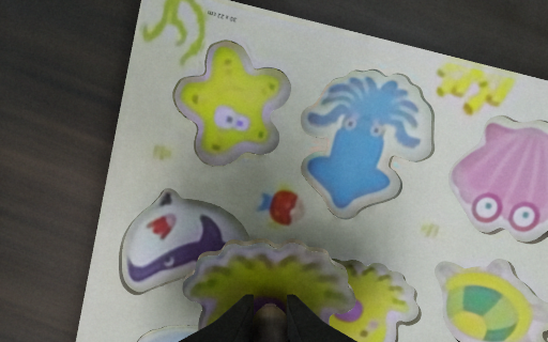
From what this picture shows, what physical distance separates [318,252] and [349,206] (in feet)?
0.161

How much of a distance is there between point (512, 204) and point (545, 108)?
4.3 centimetres

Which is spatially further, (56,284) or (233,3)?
(56,284)

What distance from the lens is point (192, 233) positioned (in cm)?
17.2

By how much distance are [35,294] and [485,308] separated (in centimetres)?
21.1

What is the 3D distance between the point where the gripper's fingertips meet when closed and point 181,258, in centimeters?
6.2

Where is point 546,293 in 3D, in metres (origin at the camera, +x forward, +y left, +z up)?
(0.169, -0.121, -0.055)

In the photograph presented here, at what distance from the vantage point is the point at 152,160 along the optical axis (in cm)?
16.4

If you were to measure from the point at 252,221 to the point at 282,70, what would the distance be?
6.7 cm

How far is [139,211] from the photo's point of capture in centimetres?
16.7

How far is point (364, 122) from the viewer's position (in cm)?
16.5

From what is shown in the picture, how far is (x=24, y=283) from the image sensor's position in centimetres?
18.2

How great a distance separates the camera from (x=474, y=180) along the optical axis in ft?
0.548

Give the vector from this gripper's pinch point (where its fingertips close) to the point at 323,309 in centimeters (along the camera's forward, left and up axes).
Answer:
(0.3, -1.8, 0.0)

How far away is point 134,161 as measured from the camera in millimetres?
165

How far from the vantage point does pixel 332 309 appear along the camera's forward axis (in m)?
0.131

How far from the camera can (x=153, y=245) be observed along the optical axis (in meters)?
0.173

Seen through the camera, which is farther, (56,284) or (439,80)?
(56,284)

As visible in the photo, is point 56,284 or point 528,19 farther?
point 56,284

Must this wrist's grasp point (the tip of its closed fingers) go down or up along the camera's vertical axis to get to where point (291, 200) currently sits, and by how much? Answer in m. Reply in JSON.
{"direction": "up", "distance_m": 0.035}

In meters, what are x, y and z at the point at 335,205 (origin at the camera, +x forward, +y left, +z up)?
(0.170, -0.027, -0.016)

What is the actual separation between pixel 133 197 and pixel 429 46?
144mm

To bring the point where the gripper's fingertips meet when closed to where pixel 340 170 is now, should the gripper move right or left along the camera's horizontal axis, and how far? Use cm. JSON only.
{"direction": "right", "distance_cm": 3.1}

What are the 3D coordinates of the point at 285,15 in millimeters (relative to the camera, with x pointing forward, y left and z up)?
(156, -5, 64)

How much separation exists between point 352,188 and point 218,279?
7.3cm
